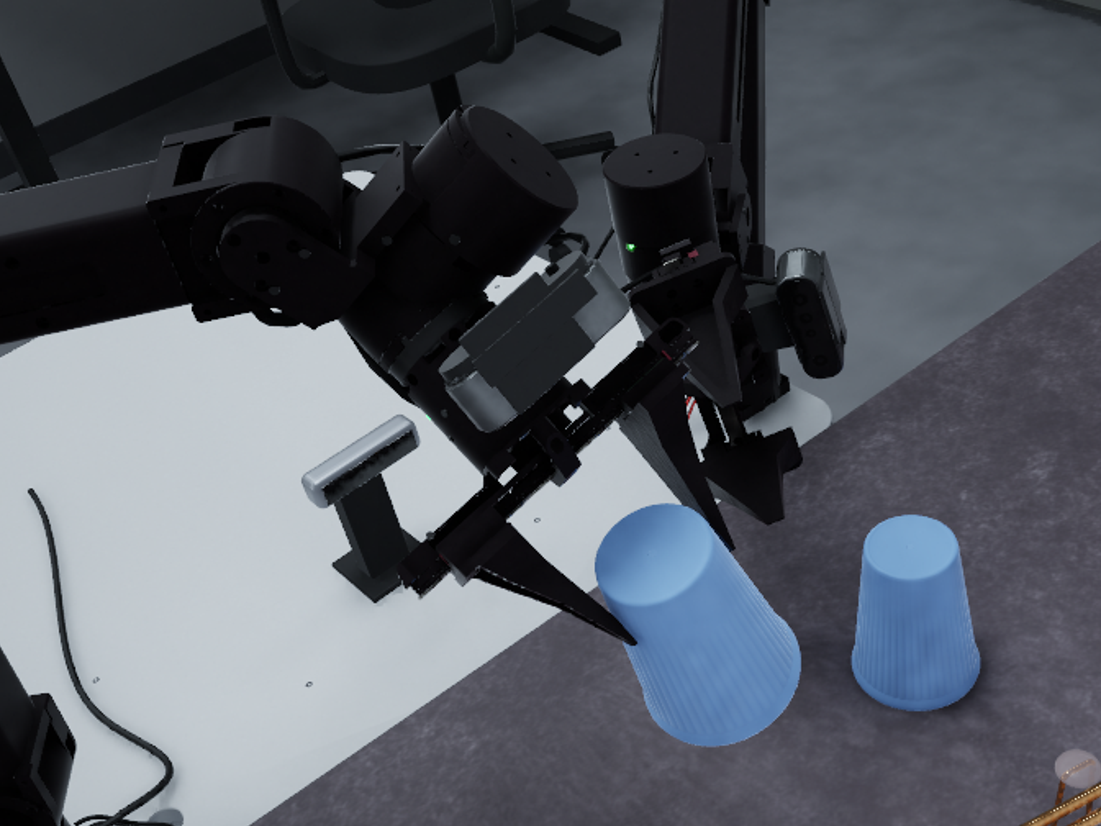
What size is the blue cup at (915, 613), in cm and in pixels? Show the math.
Actual size ~ 12.3 cm
Edges: (915, 515), (915, 711)
Apparent size = 711 - 515 = 196 px
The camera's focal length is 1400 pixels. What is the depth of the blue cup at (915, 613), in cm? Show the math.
Distance = focal length * actual size / apparent size = 1400 * 12.3 / 196 = 87.9 cm
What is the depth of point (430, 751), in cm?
90.6
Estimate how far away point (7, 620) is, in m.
1.087
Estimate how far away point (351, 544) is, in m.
1.035
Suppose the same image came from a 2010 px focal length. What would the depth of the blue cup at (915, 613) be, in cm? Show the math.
Distance = focal length * actual size / apparent size = 2010 * 12.3 / 196 = 126.1 cm
